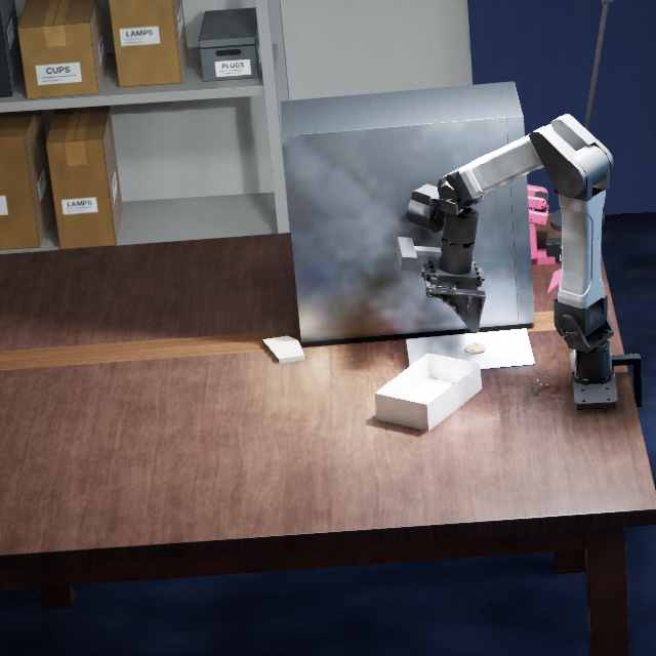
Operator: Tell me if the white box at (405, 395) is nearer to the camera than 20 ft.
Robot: yes
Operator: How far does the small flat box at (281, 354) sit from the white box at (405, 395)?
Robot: 0.9 ft
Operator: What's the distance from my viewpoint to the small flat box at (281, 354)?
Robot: 14.9 ft
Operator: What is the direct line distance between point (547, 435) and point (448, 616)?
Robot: 3.4 ft
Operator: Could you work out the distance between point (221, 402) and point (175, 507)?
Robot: 1.2 ft
